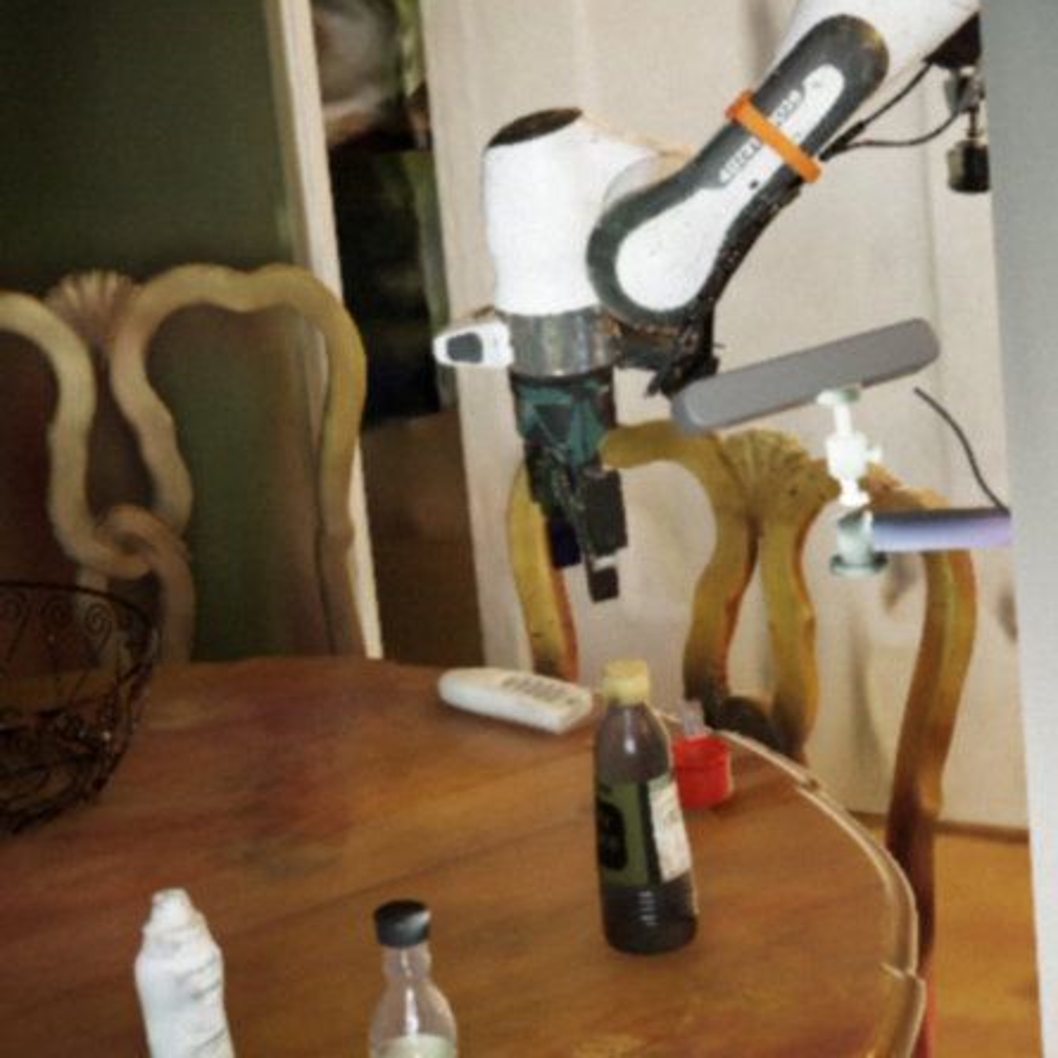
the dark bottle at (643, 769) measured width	0.06 meters
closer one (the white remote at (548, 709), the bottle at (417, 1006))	The bottle
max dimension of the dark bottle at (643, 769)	0.19 meters
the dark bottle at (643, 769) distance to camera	3.37 meters
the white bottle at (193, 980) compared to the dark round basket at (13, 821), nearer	The white bottle
